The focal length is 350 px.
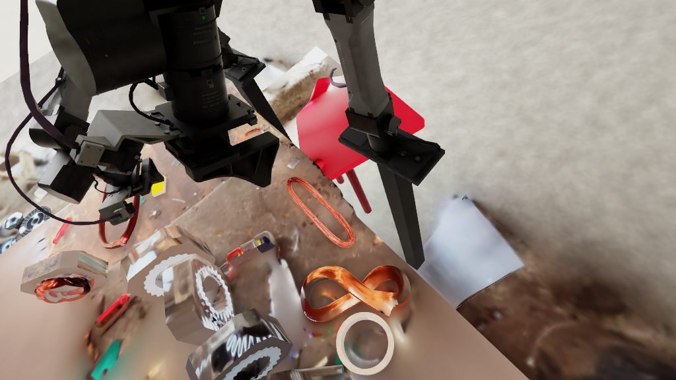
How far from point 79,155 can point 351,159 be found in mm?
971

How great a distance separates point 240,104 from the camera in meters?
0.40

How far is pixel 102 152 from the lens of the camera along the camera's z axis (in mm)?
296

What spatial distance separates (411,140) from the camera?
29.66 inches

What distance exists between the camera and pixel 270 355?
0.55 meters

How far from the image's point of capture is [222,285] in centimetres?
67.2

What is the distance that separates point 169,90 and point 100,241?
698mm

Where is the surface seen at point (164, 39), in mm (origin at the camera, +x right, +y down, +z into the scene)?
(-149, -129, 300)

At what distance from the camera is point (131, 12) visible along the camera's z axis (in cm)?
26.5

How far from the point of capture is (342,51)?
0.54 metres

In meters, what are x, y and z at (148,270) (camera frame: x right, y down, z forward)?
(-0.340, 0.144, 0.629)

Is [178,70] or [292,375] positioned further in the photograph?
[292,375]

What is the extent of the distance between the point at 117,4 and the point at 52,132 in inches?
4.58

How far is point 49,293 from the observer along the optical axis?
0.75 meters

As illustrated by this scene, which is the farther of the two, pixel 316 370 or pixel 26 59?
pixel 316 370

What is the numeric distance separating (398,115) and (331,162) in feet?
0.97

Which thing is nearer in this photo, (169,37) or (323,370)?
(169,37)
